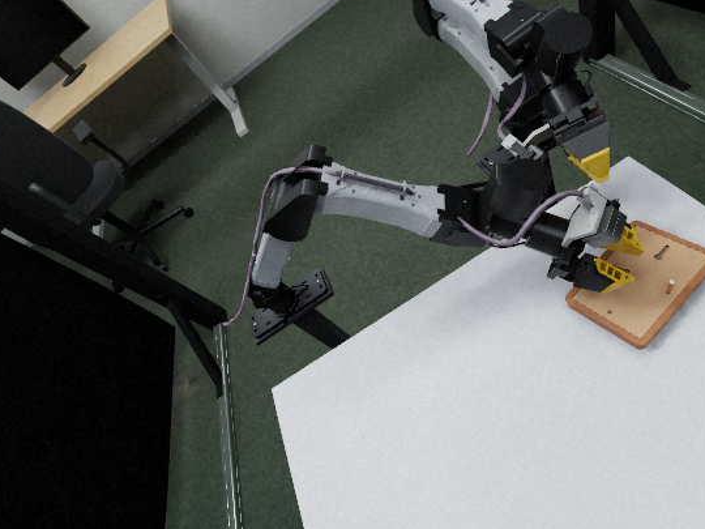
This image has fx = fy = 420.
From where the camera sits, does pixel <330, 477> lie nearer than pixel <639, 463>?
A) No
B) Yes
A
For pixel <674, 0> and pixel <505, 63>, which is farther from the camera?
A) pixel <505, 63>
B) pixel <674, 0>
B
Estimate depth: pixel <15, 383>.
A) 55.0 centimetres
B) 117.1 centimetres
B
what is distance of pixel <474, 42> to the camera
A) 44.2 centimetres
B) 75.6 centimetres
B
Report the depth value at pixel <529, 107>.
A) 123.3 centimetres
B) 42.0 centimetres
C) 72.0 centimetres
C
Between pixel <15, 383> and pixel <674, 0>, how far is it?
A) 73.8 centimetres
B) 239.1 centimetres
C) 132.9 centimetres
B
